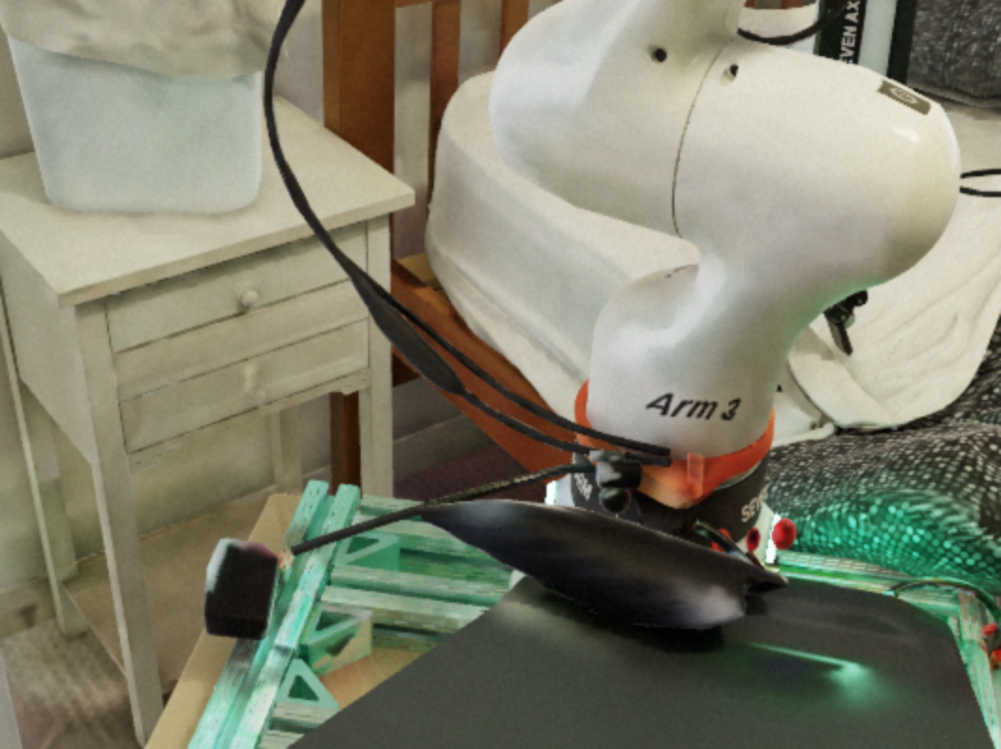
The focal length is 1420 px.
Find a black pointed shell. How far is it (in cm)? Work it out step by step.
Position in the image: (577, 558)
Opposite edges: (430, 506), (745, 611)
Apparent span = sqrt((745 - 430)^2 + (611 - 506)^2) = 332 px
Real span ≈ 16.6 cm
Depth = focal length * real span / apparent span = 1420 * 16.6 / 332 = 71.0 cm
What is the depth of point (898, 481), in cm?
96.0
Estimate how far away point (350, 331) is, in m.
1.619
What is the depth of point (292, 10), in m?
0.722
